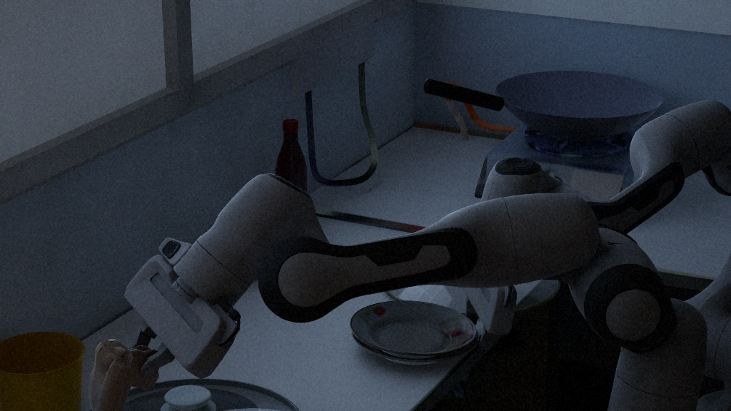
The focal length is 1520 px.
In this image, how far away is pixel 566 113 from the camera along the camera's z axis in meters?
3.193

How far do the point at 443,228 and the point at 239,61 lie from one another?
0.980 m

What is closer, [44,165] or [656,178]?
[44,165]

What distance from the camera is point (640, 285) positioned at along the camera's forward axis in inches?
71.80

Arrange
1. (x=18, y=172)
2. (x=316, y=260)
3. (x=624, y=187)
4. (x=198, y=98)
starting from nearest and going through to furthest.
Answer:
1. (x=316, y=260)
2. (x=18, y=172)
3. (x=198, y=98)
4. (x=624, y=187)

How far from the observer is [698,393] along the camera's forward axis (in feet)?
6.398

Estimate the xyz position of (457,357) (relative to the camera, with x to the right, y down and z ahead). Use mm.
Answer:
(143, 236, 2368)

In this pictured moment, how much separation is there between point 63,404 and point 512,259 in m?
0.743

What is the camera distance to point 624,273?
183.3cm

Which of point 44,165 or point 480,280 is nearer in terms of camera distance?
point 480,280

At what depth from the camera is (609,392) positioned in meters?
3.282

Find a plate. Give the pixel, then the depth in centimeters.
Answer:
(380, 321), 248.7 centimeters

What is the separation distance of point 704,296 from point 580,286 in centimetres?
67.9

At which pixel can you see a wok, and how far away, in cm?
(593, 114), 318.3 cm

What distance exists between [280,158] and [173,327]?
3.384ft

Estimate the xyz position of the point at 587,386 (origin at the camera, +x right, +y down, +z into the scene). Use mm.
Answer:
(485, 396, 3335)

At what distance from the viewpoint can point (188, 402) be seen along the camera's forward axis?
6.900 ft

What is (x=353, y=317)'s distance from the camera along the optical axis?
245.4 centimetres

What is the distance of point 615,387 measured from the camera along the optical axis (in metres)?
1.968
